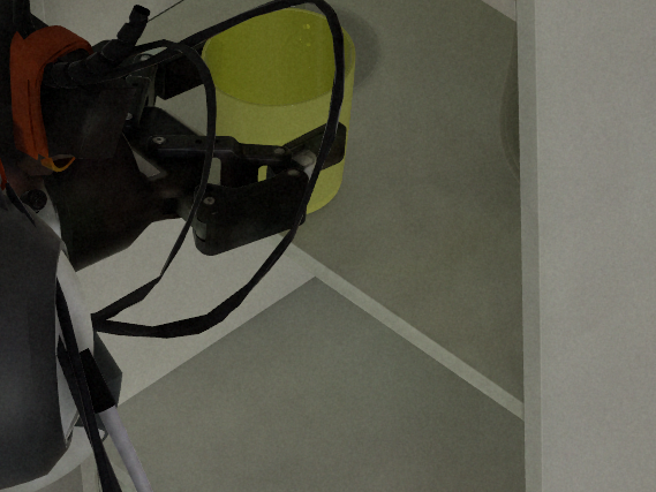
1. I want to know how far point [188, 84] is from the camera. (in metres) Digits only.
2.24
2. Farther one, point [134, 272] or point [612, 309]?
point [134, 272]
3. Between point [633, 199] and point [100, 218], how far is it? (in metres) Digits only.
0.25
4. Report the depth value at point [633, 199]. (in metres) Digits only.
2.10
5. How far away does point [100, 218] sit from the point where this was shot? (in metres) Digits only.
2.12
